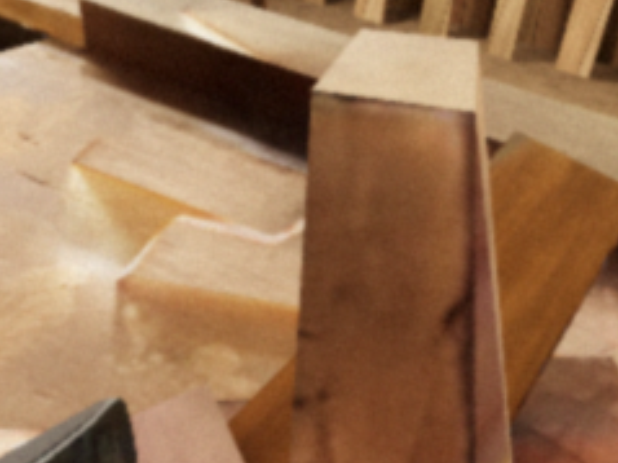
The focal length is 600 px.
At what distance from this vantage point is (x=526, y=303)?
0.903 ft

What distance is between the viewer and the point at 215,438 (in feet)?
0.772

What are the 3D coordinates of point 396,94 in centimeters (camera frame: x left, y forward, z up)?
(-1.6, 10.9, 2.5)

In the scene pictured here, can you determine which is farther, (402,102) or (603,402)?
(603,402)

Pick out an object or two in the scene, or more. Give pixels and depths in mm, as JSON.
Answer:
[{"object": "long wood plank", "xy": [254, 63], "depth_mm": 572}]

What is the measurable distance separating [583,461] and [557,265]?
0.088 meters

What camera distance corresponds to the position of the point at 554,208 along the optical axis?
1.029 feet

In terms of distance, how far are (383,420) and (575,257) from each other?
17.9 centimetres

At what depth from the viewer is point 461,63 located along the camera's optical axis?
123 millimetres

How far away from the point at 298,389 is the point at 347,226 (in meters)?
0.050

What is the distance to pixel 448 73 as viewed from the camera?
118 mm

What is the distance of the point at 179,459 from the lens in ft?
0.760

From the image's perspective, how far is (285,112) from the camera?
580mm

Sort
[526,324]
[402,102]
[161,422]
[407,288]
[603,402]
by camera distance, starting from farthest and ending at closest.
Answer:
[603,402]
[526,324]
[161,422]
[407,288]
[402,102]

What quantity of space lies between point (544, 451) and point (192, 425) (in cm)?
15.2

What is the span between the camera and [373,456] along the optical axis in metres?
0.167

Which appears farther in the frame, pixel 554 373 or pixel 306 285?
pixel 554 373

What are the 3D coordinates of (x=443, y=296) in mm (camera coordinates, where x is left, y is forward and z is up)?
(-30, 132, -14)
